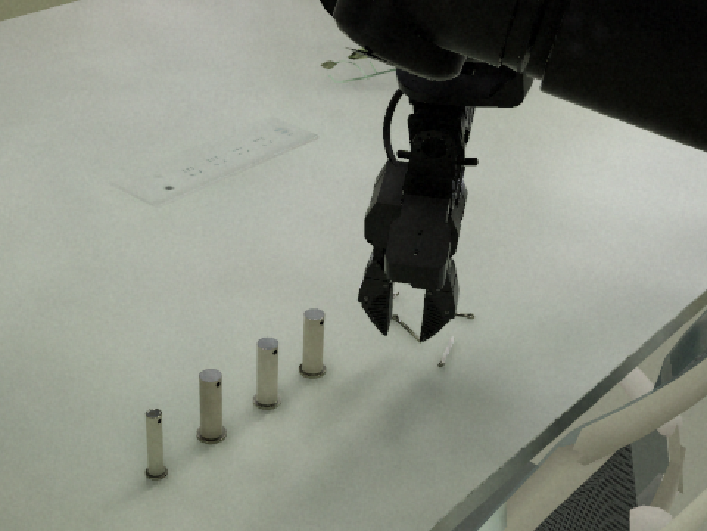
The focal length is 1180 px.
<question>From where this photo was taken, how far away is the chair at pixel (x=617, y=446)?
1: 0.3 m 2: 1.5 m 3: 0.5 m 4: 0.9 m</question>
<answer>4</answer>
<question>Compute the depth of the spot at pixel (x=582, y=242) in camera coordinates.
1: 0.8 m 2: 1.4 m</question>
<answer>2</answer>
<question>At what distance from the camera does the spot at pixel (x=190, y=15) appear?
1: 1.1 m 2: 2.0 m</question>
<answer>2</answer>
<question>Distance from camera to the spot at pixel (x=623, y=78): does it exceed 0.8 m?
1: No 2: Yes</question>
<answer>1</answer>
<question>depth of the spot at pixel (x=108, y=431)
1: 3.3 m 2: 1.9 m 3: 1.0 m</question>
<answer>3</answer>
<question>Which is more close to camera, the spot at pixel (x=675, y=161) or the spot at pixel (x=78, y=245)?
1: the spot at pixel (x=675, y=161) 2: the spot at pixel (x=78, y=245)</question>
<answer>2</answer>
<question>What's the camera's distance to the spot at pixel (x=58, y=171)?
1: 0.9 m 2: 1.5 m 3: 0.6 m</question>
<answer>2</answer>
